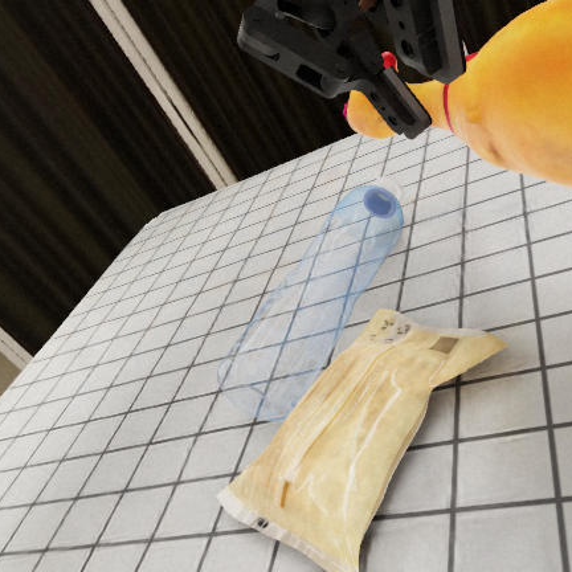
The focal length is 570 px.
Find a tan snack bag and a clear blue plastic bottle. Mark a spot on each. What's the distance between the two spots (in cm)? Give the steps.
Tan snack bag: pixel (367, 423), depth ≈ 28.5 cm
Clear blue plastic bottle: pixel (360, 237), depth ≈ 41.0 cm
Difference in the image plane ≈ 10.4 cm
Depth difference = 41.0 - 28.5 = 12.5 cm
Straight-line distance = sqrt(difference in the image plane^2 + depth difference^2) = sqrt(10.4^2 + 12.5^2) = 16.3 cm
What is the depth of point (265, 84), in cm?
108.0
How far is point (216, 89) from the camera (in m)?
1.107
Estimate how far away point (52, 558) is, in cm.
36.5
